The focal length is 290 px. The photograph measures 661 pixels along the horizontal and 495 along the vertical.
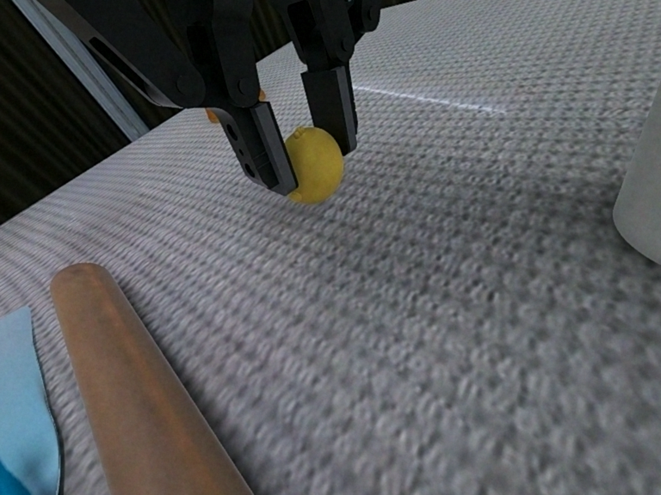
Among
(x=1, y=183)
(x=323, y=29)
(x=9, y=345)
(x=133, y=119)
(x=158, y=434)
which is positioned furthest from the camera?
(x=133, y=119)

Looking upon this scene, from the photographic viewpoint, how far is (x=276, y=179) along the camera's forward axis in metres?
0.120

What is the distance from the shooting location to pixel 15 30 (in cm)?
38.4

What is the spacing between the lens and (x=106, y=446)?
0.084 metres

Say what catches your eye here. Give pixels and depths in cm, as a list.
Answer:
- brown wooden rolling pin (130, 414): 8.8 cm

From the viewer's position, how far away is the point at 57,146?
1.433 feet

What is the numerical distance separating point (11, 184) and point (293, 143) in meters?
0.522

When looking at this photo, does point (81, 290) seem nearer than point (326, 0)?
No

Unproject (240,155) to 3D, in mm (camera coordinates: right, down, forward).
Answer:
(-36, -37, 115)

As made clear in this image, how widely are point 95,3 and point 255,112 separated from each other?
4.5cm

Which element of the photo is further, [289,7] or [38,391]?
[38,391]

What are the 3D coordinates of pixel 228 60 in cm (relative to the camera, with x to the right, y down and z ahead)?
(-3.1, -5.7, 8.7)

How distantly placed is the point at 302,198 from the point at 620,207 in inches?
4.93

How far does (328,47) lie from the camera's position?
11.3 centimetres

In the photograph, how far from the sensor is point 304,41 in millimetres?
122

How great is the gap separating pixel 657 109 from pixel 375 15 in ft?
0.331

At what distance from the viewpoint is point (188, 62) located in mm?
81

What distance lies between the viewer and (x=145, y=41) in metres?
0.073
